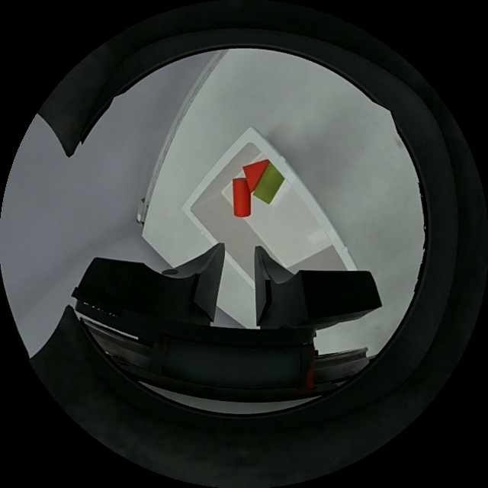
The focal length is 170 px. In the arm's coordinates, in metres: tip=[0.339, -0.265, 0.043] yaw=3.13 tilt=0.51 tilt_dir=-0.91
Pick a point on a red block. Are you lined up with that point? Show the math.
Red block: pixel (243, 204)
Where the gripper would land: (270, 206)
Error right in the picture ≈ -0.031 m
Error up in the picture ≈ 0.005 m
Picture right, in the arm's axes = (cos(yaw), sin(yaw)) = (cos(3.13), sin(3.13)) = (-1.000, 0.012)
Picture up, in the arm's axes = (-sin(yaw), cos(yaw)) = (-0.012, -1.000)
Move = error right · picture right + error up · picture up = -0.031 · (-1.000, 0.012) + 0.005 · (-0.012, -1.000) = (0.031, -0.005) m
Goal = tip + move = (0.339, -0.265) + (0.031, -0.005) = (0.370, -0.270) m
Distance to move = √(0.031² + (-0.005)²) = 0.031 m
Lined up (within 0.02 m)? 0.031 ≥ 0.02, so no
